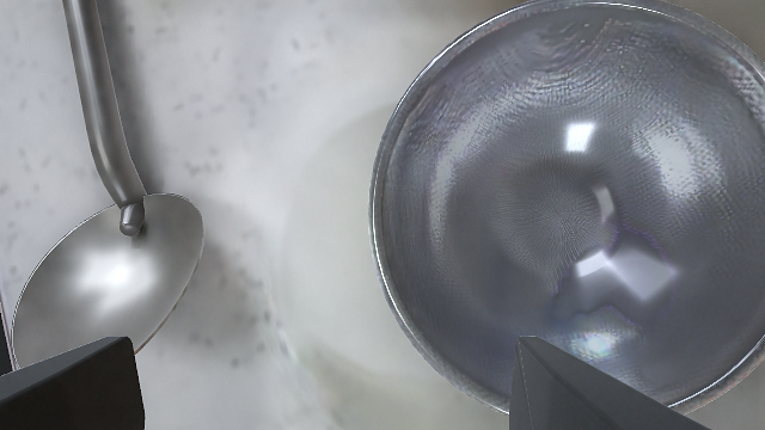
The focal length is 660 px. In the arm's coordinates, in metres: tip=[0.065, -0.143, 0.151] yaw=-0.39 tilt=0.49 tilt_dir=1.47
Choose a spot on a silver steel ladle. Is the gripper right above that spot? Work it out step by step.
Silver steel ladle: at (136, 234)
Where the gripper would land: (430, 298)
Error right in the picture ≈ -0.139 m
Error up in the picture ≈ 0.027 m
Picture right, in the arm's axes = (cos(yaw), sin(yaw)) = (cos(-0.39), sin(-0.39)) = (0.925, -0.380)
Picture up, in the arm's axes = (-sin(yaw), cos(yaw)) = (0.380, 0.925)
Move = error right × picture right + error up × picture up = -0.139 × (0.925, -0.380) + 0.027 × (0.380, 0.925) = (-0.118, 0.078) m
New position = tip + move = (0.065, -0.143) + (-0.118, 0.078) = (-0.053, -0.065) m
Distance to move = √((-0.118)² + 0.078²) = 0.141 m
Lined up (within 0.02 m)? 0.141 ≥ 0.02, so no
